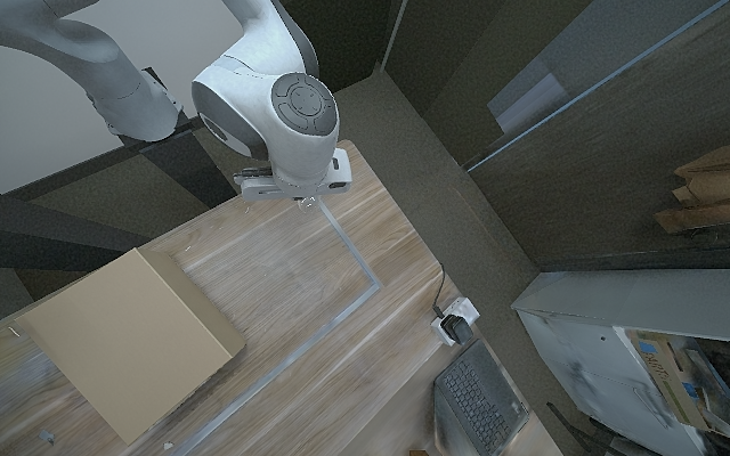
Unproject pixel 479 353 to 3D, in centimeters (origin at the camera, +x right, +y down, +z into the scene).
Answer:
(39.3, 43.2, 81.7)

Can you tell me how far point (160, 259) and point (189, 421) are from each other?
1.270 feet

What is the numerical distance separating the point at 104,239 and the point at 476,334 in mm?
1458

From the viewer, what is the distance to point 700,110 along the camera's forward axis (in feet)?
2.92

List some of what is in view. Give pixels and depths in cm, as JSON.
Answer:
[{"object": "brown cardboard box", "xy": [162, 324], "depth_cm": 47.7}, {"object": "black block", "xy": [460, 326], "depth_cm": 67.2}, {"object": "laptop", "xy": [462, 399], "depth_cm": 76.8}]

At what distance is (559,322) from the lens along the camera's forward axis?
4.921ft

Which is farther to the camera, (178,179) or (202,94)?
(178,179)

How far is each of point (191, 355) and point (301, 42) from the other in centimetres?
58.6

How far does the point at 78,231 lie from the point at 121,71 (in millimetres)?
693

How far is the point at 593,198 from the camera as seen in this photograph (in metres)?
1.35

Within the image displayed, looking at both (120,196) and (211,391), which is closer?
(211,391)

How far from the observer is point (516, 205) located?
181.1cm

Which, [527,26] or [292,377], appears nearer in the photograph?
[292,377]

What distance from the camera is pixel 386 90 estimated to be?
2002 millimetres

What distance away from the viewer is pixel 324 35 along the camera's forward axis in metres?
1.35

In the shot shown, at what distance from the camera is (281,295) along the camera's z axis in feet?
2.19

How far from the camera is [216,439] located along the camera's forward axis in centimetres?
56.5

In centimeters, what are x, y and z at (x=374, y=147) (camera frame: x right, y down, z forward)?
(7.5, -62.6, 185.4)
